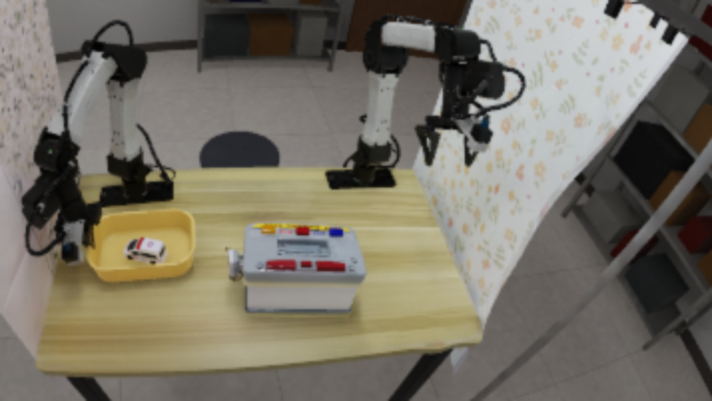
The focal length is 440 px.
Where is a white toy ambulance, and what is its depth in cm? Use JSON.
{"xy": [158, 250], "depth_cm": 88.6}
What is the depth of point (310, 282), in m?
0.81
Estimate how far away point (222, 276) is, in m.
0.94
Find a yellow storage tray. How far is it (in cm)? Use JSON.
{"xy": [116, 238], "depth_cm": 93.5}
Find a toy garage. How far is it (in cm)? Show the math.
Position in the image: (316, 284)
Opposite edges: (239, 269), (364, 269)
Size in the image = 364 − 239 = 125 px
Real size ≈ 23.3 cm
Distance from the camera = focal length × real size / size in the image = 440 × 23.3 / 125 = 82.0 cm
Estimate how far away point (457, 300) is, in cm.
102.1
